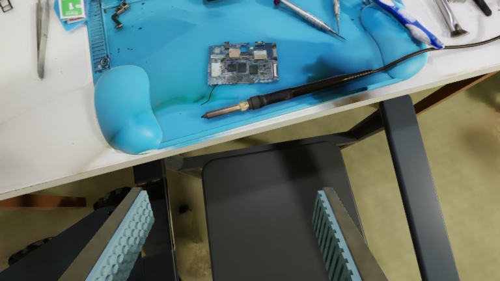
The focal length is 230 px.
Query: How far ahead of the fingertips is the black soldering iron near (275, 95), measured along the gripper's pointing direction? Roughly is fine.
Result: 7 inches more.
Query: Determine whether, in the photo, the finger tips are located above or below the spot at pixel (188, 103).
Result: The finger tips appear below the spot at pixel (188, 103) in the photo.
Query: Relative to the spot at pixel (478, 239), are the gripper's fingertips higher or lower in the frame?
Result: The gripper's fingertips are higher in the frame.
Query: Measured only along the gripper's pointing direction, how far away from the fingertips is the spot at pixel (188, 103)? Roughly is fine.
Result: 7 inches from the fingertips.
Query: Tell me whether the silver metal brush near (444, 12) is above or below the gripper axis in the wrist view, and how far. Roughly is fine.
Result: A correction of 4 inches up.
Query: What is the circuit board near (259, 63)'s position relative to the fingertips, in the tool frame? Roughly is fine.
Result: Head 1 inch right, 1 inch up and 9 inches forward.
